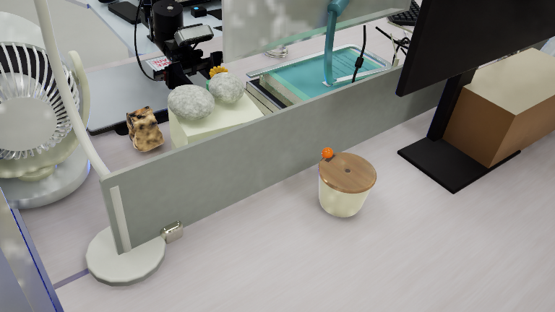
Please tell me the depth of the wooden lid at x=341, y=165 as seen from the camera. 0.773 m, roughly.
How far back from the lens is the black slab at x=131, y=11? It's 1.497 m away.
What's the distance between the black book at x=264, y=94 and the black slab at x=131, y=11? Around 0.770 m, point to point.
